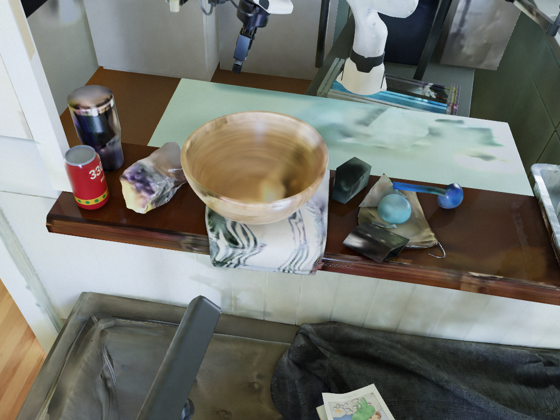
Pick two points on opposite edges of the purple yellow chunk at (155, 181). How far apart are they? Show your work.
True size ≈ 10.0 cm
Edge pixels: (141, 159), (168, 201)
Size in pixels = sqrt((168 - 141)^2 + (201 - 159)^2) = 50 px
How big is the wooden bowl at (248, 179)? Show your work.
True size ≈ 27.1 cm
Edge pixels: (182, 167), (326, 167)
Size in pixels = 326 - 182 = 144 px
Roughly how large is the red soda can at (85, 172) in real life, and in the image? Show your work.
True size ≈ 12.8 cm
Edge pixels: (76, 145), (97, 208)
Size in pixels = sqrt((97 - 76)^2 + (208 - 145)^2) = 66 px
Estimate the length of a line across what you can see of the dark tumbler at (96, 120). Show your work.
True size ≈ 18.7 cm
Edge pixels: (85, 85), (112, 171)
Size in pixels = sqrt((112 - 85)^2 + (171 - 85)^2) = 90 px
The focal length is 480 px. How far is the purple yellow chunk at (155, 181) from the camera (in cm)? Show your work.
Depth = focal length * true size / size in pixels = 480 * 10.0 / 50 = 96.0 cm
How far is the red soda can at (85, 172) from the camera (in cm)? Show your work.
Depth = focal length * true size / size in pixels = 480 * 12.8 / 66 = 93.1 cm
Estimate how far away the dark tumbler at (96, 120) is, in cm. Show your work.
Depth = focal length * true size / size in pixels = 480 * 18.7 / 90 = 99.7 cm
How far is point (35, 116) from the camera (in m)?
0.866
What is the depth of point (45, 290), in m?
1.297
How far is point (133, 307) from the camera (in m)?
1.242
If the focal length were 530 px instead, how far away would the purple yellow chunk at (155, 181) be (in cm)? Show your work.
Depth = focal length * true size / size in pixels = 530 * 10.0 / 50 = 106.0 cm
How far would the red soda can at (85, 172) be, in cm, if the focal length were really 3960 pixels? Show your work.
Depth = focal length * true size / size in pixels = 3960 * 12.8 / 66 = 768.0 cm
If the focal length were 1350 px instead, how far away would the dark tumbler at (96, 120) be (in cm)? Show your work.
Depth = focal length * true size / size in pixels = 1350 * 18.7 / 90 = 280.5 cm
